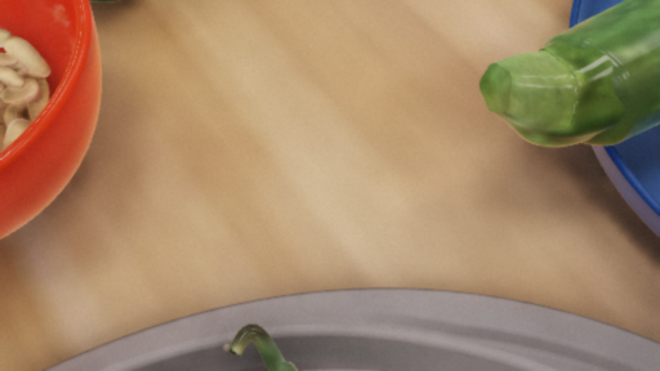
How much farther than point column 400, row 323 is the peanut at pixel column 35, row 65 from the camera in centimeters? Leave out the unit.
3.3
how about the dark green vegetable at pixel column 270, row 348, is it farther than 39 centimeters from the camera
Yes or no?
No
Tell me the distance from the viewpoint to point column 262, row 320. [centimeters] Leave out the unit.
17.9
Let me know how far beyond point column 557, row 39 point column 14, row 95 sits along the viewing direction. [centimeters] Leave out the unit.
3.2
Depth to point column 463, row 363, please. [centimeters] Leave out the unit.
17.8
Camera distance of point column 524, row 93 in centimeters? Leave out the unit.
16.2
